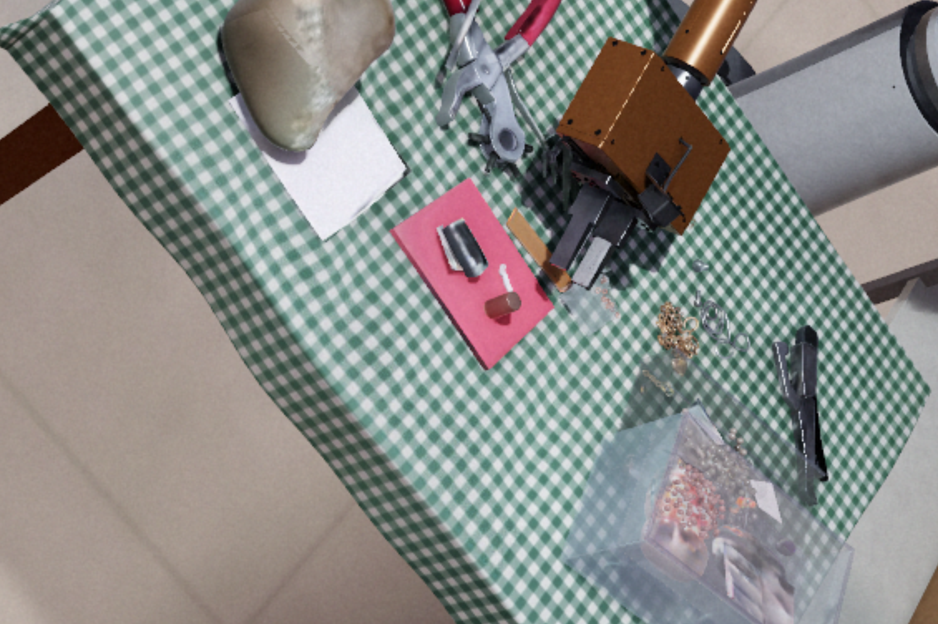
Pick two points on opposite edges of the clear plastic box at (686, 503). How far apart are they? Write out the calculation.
True span ≈ 22.7 cm
Edges: (601, 440), (839, 616)
Apparent span = sqrt((839 - 601)^2 + (616 - 440)^2) = 296 px
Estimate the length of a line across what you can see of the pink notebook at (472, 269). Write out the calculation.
True span ≈ 12.2 cm
Edges: (429, 204), (520, 340)
Apparent span = sqrt((520 - 429)^2 + (340 - 204)^2) = 164 px
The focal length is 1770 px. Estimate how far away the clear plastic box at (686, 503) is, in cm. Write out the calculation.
Depth = focal length * true span / apparent span = 1770 * 22.7 / 296 = 135.7 cm
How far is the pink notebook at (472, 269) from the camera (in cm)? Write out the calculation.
Depth = focal length * true span / apparent span = 1770 * 12.2 / 164 = 131.7 cm
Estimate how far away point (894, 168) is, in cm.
179.2
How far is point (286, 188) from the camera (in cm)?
122.1
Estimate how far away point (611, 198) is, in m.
1.32
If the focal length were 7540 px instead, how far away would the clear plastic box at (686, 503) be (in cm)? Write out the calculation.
Depth = focal length * true span / apparent span = 7540 * 22.7 / 296 = 578.2 cm
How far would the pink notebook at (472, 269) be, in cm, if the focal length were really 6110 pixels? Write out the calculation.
Depth = focal length * true span / apparent span = 6110 * 12.2 / 164 = 454.5 cm
